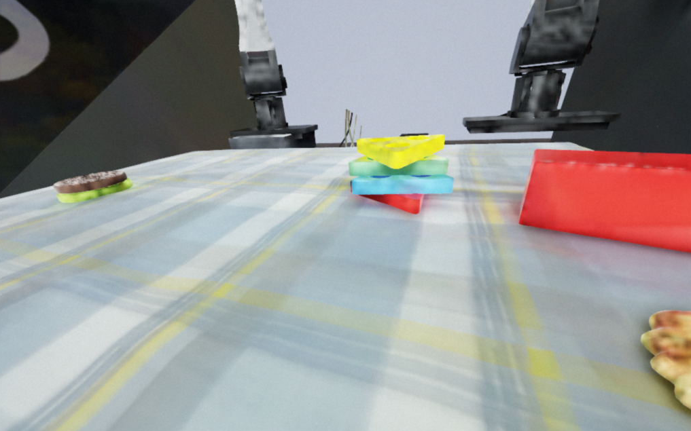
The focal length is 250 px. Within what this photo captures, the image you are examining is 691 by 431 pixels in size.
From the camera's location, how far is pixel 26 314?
0.250ft

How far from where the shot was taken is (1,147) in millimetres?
68

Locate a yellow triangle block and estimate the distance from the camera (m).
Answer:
[408,152], 0.117 m

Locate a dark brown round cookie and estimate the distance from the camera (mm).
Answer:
(87, 180), 192 mm

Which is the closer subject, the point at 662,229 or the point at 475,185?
the point at 662,229

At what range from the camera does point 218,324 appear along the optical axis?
6.9cm

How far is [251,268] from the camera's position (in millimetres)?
93

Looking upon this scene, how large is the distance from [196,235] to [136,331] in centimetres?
6.1

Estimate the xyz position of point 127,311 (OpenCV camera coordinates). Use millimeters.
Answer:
(-68, 30, 76)

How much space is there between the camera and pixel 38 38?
0.072 meters

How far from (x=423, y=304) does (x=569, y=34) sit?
0.443 meters

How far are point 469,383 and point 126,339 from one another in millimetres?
86

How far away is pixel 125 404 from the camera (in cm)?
5.1

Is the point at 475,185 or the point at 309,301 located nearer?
the point at 309,301

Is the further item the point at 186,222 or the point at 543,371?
the point at 186,222

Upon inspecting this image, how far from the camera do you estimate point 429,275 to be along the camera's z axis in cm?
8.3

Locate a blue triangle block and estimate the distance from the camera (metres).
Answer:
(436, 184), 0.125 metres

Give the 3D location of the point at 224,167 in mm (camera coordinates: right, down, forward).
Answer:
(-131, -52, 265)

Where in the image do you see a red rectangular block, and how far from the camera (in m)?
[645,206], 0.084 m

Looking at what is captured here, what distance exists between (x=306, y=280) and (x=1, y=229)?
20.7 cm

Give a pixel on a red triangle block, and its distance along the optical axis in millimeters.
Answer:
(407, 203), 127 millimeters

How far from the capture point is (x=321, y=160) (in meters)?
0.259
